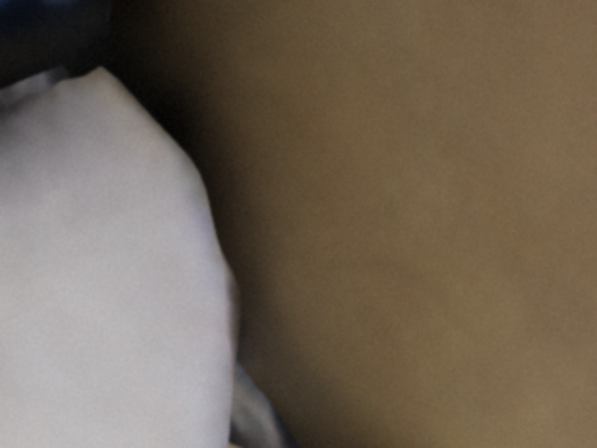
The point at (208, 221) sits 0.29 meters from the camera.
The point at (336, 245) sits 0.31 meters from the camera.
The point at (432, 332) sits 0.29 meters from the camera.
